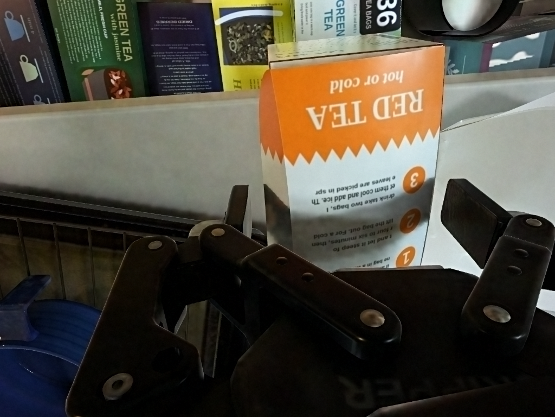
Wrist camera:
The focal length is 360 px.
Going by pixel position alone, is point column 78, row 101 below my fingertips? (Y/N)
N.
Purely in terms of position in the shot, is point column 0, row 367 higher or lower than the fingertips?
Point column 0, row 367 is lower in the shot.
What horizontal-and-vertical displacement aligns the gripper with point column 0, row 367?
Go 23.7 centimeters to the left and 15.9 centimeters down.
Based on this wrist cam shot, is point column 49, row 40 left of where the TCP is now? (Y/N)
Y
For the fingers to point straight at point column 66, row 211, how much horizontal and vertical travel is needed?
That's 16.3 centimeters to the left and 3.6 centimeters down.
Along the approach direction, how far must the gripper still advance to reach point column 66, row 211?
4.8 centimeters or so.
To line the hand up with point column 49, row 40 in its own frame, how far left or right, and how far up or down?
The sideways and vertical offset from the gripper's axis to point column 49, row 40 is 23.6 centimeters to the left and 5.4 centimeters up.
